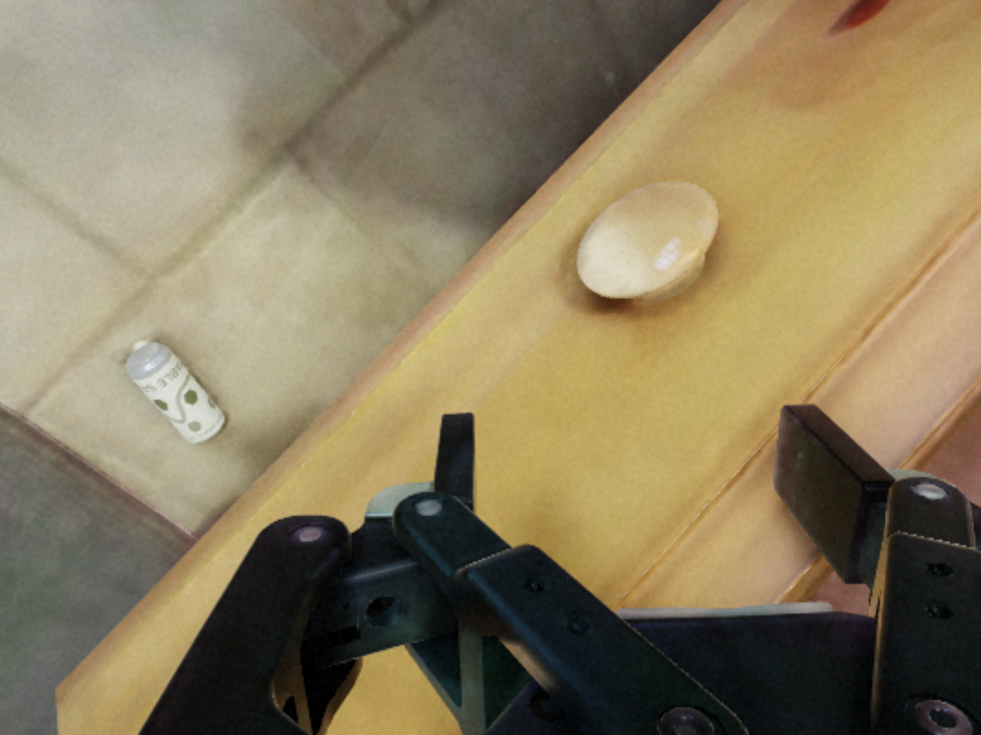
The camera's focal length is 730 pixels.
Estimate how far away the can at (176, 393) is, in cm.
62.0
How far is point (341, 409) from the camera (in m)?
0.287
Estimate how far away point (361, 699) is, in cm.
20.0
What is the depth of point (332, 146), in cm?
63.9
